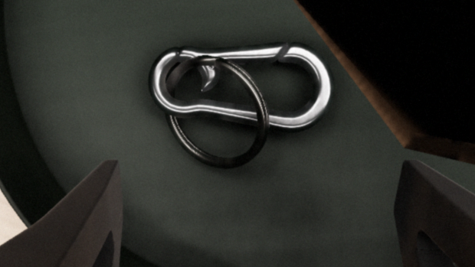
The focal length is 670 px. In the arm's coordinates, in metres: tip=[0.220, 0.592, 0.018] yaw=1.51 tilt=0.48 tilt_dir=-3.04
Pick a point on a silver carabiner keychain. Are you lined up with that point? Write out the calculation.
Silver carabiner keychain: pixel (299, 122)
Where the gripper would land: (260, 147)
Gap right in the picture ≈ 0.009 m
Gap up in the picture ≈ 0.009 m
Picture right, in the arm's axes = (cos(yaw), sin(yaw)) = (cos(1.51), sin(1.51)) = (0.061, 0.998)
Picture up, in the arm's axes = (-sin(yaw), cos(yaw)) = (-0.998, 0.061)
Move = gap right × picture right + gap up × picture up = 0.009 × (0.061, 0.998) + 0.009 × (-0.998, 0.061) = (-0.008, 0.010) m
Goal = tip + move = (0.220, 0.592) + (-0.008, 0.010) = (0.212, 0.602) m
Distance to move = √((-0.008)² + 0.010²) = 0.013 m
Lined up (within 0.02 m)? 0.013 < 0.02, so yes
